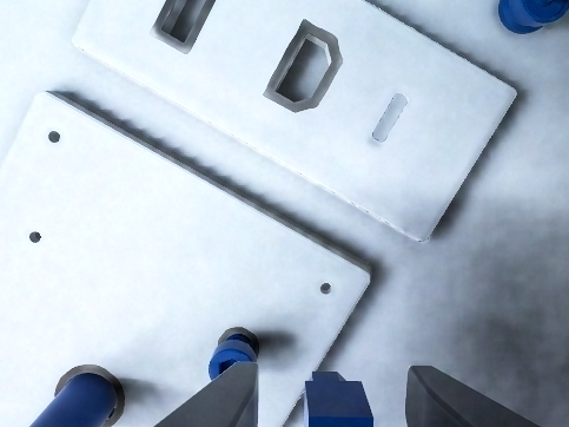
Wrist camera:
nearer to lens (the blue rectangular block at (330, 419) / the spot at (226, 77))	blue rectangular block at (330, 419)
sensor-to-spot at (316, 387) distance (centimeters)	12
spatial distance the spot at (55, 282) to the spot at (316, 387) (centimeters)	9
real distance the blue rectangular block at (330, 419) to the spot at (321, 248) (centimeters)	7
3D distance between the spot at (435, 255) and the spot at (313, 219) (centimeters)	4
